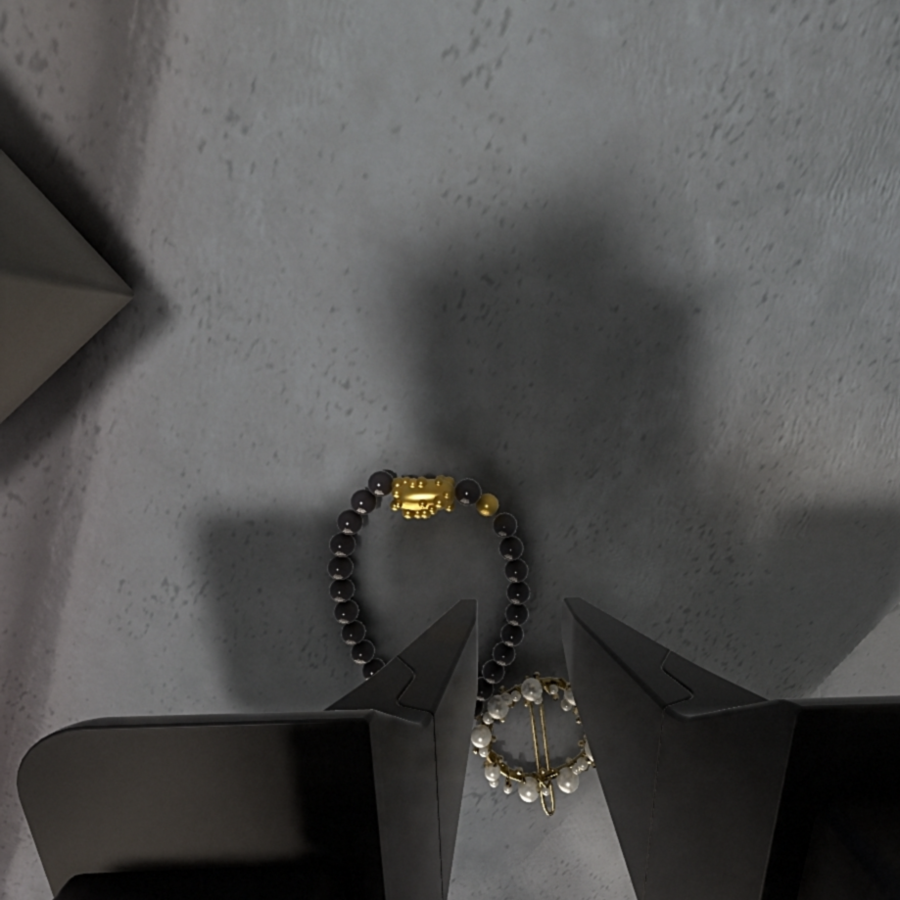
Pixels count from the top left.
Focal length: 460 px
Input: With depth held fixed, what translation aligns the gripper with the round white pearl hair clip? (in cm)
Output: 1.5 cm to the right, 5.8 cm down
Input: Up-down offset from the TCP line to the spot at (681, 639), per the wrist camera? (in cm)
Output: 1.7 cm down
Input: Shift needed to aim at the spot at (858, 538), excluding any forward motion? (in cm)
Output: 9.6 cm to the right, 1.4 cm up
Input: Break down the path from the hand to the spot at (736, 56) into its three gripper-frame parts. (in cm)
Output: 4.4 cm to the right, 12.1 cm up, 1.2 cm forward
